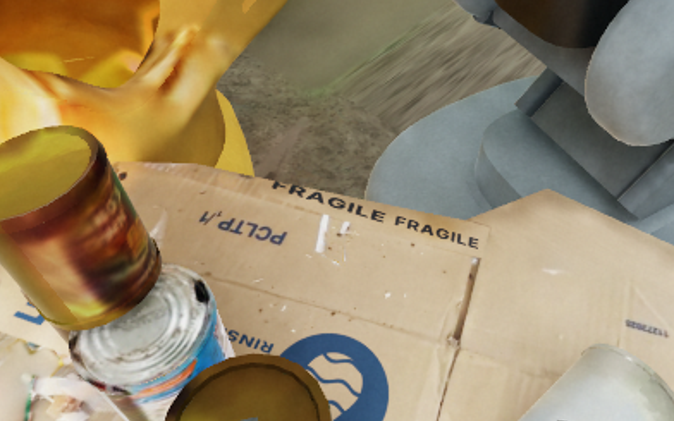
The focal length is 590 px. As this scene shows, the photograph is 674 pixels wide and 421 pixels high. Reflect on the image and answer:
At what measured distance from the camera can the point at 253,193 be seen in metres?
0.56

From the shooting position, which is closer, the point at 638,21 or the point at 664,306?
the point at 638,21

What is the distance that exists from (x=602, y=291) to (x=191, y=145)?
500 millimetres

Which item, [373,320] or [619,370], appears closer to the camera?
[619,370]

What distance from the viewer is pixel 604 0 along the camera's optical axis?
0.42 metres

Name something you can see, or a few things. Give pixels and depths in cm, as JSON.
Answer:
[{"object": "brown can", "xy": [79, 215], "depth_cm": 29.7}]

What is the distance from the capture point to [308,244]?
1.695 ft

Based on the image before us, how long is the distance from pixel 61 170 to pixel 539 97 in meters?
0.57

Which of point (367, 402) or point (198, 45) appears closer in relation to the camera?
point (367, 402)

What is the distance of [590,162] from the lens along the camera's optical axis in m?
0.65

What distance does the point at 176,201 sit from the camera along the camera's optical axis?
559mm

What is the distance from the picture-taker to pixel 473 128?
2.796ft

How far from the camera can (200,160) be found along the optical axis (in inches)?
30.46

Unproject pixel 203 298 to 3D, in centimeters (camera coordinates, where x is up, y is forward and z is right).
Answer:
(-5.1, 35.8, -7.7)

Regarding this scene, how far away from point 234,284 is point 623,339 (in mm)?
306

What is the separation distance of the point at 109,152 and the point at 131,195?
0.07 metres

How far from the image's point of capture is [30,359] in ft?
1.54

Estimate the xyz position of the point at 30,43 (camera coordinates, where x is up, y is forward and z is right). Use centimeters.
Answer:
(26.3, 96.9, -47.8)
